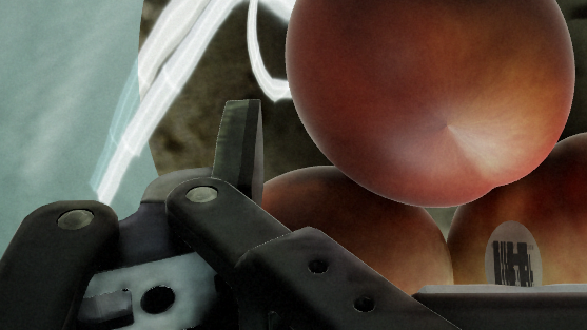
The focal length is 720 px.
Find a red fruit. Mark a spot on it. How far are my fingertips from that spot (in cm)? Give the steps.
Where the fingertips would meet: at (432, 119), depth ≈ 17.3 cm
Red fruit: at (411, 24), depth ≈ 14.3 cm
Ahead = object depth - fingertip depth = 14.3 - 17.3 = -3.0 cm
Right of the fingertips ≈ -0.8 cm
Down from the fingertips ≈ -2.1 cm
Distance = sqrt(ahead^2 + right^2 + down^2) = sqrt((-3.0)^2 + (-0.8)^2 + (-2.1)^2) = 3.7 cm
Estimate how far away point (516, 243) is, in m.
0.17
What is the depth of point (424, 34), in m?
0.14
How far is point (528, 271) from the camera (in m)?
0.17
